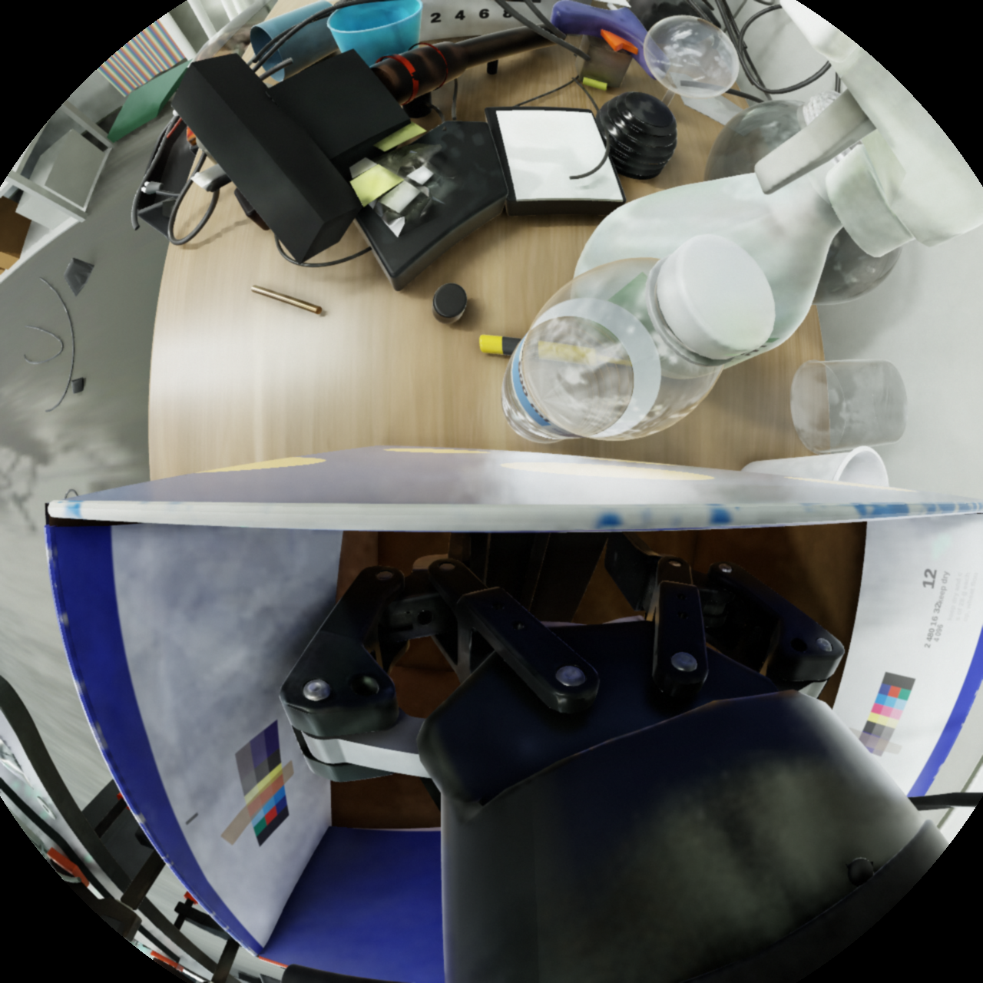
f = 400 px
[request] Compute the left/right, up/down and forward/back components of the move to the black t-shaped block at (303, 133), in the hand frame.
Options: left 137 millimetres; down 243 millimetres; forward 80 millimetres | left 137 millimetres; up 243 millimetres; forward 80 millimetres | right 137 millimetres; down 243 millimetres; forward 80 millimetres | right 137 millimetres; up 243 millimetres; forward 80 millimetres
[reply] left 137 millimetres; up 243 millimetres; forward 80 millimetres
[request] Compute the left/right, up/down and forward/back components of the move to the black angled box at (417, 207), in the hand frame.
Options: left 62 millimetres; up 183 millimetres; forward 106 millimetres | left 62 millimetres; down 183 millimetres; forward 106 millimetres | right 62 millimetres; down 183 millimetres; forward 106 millimetres | right 62 millimetres; up 183 millimetres; forward 106 millimetres
[reply] left 62 millimetres; up 183 millimetres; forward 106 millimetres
[request] Compute the left/right, up/down and forward/back components of the move to the clear container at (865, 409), in the hand frame.
Options: left 256 millimetres; down 69 millimetres; forward 30 millimetres | right 256 millimetres; down 69 millimetres; forward 30 millimetres | left 256 millimetres; up 69 millimetres; forward 30 millimetres | right 256 millimetres; up 69 millimetres; forward 30 millimetres
[reply] right 256 millimetres; up 69 millimetres; forward 30 millimetres
[request] Compute the left/right, up/down and forward/back components of the move to the round clear glass, in the hand frame.
Options: left 108 millimetres; up 311 millimetres; forward 73 millimetres | right 108 millimetres; down 311 millimetres; forward 73 millimetres | left 108 millimetres; down 311 millimetres; forward 73 millimetres | right 108 millimetres; up 311 millimetres; forward 73 millimetres
[reply] right 108 millimetres; up 311 millimetres; forward 73 millimetres
